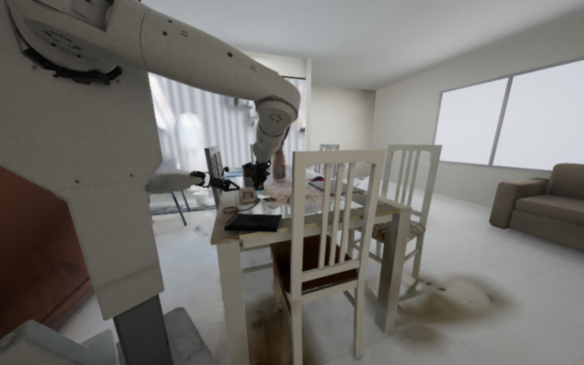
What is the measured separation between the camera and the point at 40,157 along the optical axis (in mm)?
410

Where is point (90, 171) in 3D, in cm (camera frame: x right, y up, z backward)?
(-52.5, 2.9, -46.9)

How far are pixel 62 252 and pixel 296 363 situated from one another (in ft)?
4.798

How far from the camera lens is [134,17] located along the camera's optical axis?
0.321m

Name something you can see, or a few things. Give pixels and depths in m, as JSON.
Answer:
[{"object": "chair", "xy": [307, 255], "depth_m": 1.005}, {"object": "flat black case", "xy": [261, 225], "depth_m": 0.710}, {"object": "glass vase", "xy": [276, 163], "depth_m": 1.535}]

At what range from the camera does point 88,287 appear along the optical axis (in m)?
1.195

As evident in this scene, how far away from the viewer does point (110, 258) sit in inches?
20.57

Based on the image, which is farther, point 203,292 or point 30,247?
point 203,292

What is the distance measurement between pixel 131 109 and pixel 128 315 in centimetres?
66.4

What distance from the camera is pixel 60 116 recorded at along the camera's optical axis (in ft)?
1.384

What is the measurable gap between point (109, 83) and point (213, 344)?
4.387 feet

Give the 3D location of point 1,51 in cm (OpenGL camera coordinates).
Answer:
(-57.7, 26.1, -35.8)

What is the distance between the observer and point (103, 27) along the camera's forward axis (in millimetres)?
345

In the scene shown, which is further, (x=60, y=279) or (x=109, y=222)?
(x=60, y=279)

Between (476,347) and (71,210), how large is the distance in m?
1.911

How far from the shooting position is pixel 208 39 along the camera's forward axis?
0.361m

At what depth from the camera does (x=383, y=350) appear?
1014 mm

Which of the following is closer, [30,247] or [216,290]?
[30,247]
